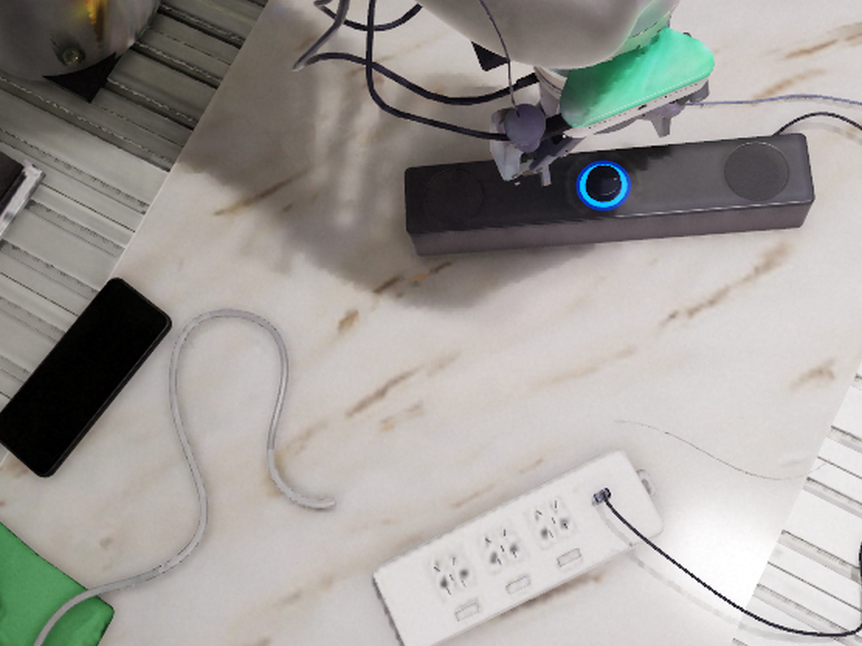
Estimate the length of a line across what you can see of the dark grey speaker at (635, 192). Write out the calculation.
Real span ~ 31.3 cm
Endpoints: (404, 210), (812, 179)
Span in pixels = sqrt((812 - 404)**2 + (210 - 179)**2) = 409 px
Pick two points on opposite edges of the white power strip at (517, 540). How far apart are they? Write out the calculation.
Real span ~ 7.2 cm
Endpoints: (499, 503), (543, 593)
Span in pixels = sqrt((543 - 499)**2 + (593 - 503)**2) = 100 px
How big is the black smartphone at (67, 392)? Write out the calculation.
Real span ~ 17.2 cm
Endpoints: (16, 456), (144, 297)
Span in pixels = sqrt((144 - 16)**2 + (456 - 297)**2) = 204 px
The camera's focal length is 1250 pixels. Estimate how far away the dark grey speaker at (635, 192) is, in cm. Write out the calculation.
Depth = focal length * real span / span in pixels = 1250 * 31.3 / 409 = 95.7 cm
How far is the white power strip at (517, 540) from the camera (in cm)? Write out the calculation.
Depth = focal length * real span / span in pixels = 1250 * 7.2 / 100 = 90.0 cm
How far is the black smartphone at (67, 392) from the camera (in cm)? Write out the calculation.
Depth = focal length * real span / span in pixels = 1250 * 17.2 / 204 = 105.4 cm
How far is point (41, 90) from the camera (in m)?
1.184
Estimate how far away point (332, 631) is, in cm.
97.3
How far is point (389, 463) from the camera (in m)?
1.006
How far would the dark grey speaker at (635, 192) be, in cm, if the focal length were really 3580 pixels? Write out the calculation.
Depth = focal length * real span / span in pixels = 3580 * 31.3 / 409 = 274.0 cm
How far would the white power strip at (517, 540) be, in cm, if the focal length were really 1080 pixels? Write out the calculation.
Depth = focal length * real span / span in pixels = 1080 * 7.2 / 100 = 77.8 cm
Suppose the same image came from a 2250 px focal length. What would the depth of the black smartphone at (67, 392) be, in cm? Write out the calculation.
Depth = focal length * real span / span in pixels = 2250 * 17.2 / 204 = 189.7 cm
